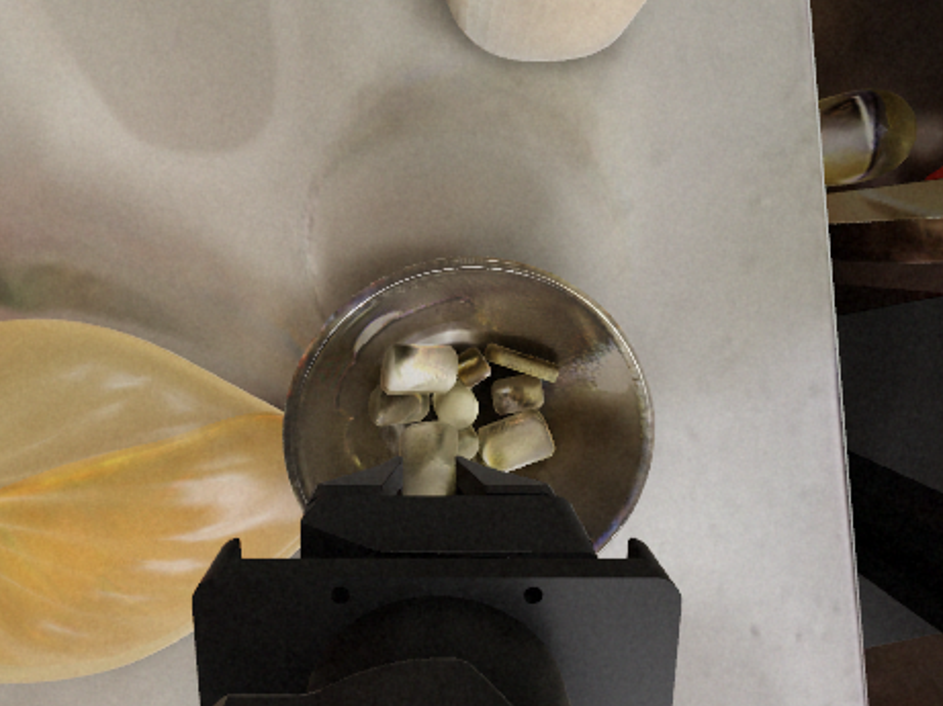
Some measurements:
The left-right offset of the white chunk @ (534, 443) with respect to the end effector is five centimetres right.
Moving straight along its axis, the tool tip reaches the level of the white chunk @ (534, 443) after one centimetre.
